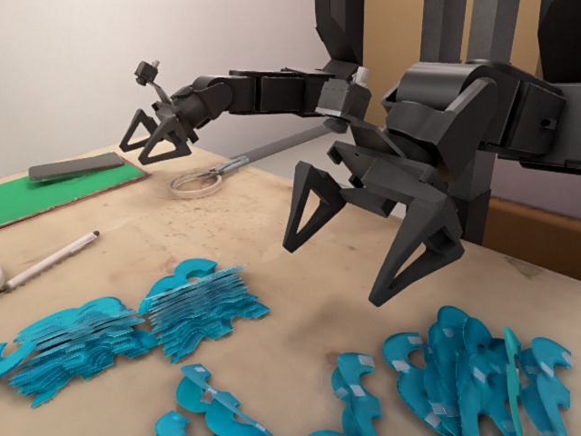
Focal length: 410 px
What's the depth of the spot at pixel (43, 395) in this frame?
317mm

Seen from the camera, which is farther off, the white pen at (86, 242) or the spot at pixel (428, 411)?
the white pen at (86, 242)

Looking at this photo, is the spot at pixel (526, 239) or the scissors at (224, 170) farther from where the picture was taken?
the spot at pixel (526, 239)

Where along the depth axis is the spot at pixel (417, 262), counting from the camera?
309mm

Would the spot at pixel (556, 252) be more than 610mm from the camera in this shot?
yes

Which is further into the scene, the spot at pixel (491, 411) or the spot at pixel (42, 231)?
the spot at pixel (42, 231)

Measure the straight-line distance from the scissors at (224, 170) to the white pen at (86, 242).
257mm

